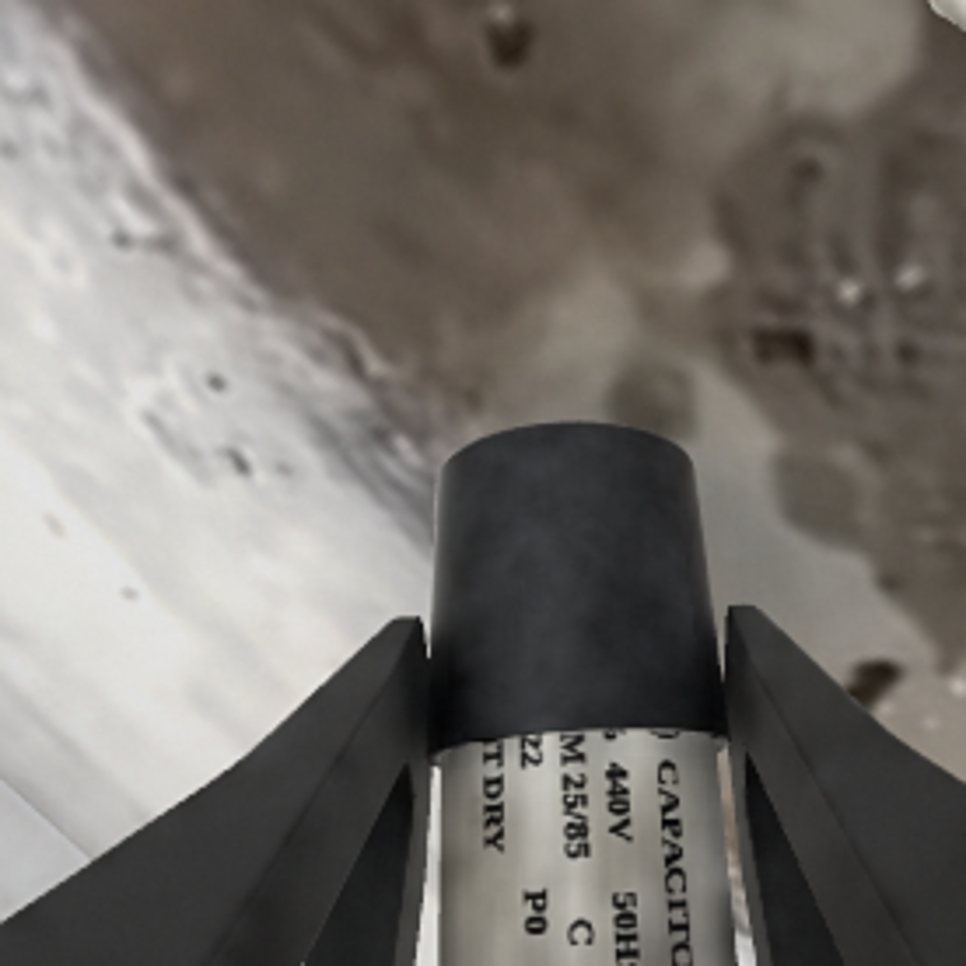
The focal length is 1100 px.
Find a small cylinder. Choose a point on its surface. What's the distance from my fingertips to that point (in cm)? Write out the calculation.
Where the fingertips would meet: at (577, 658), depth ≈ 11.5 cm
Small cylinder: at (575, 582), depth ≈ 10.0 cm
Ahead = object depth - fingertip depth = 10.0 - 11.5 = -1.5 cm
Right of the fingertips ≈ 0.0 cm
Down from the fingertips ≈ -1.0 cm
Distance = √(ahead² + right² + down²) = √((-1.5)² + 0.0² + (-1.0)²) = 1.8 cm
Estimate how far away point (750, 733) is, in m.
0.10
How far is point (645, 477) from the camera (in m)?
0.11
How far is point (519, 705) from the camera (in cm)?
9.6
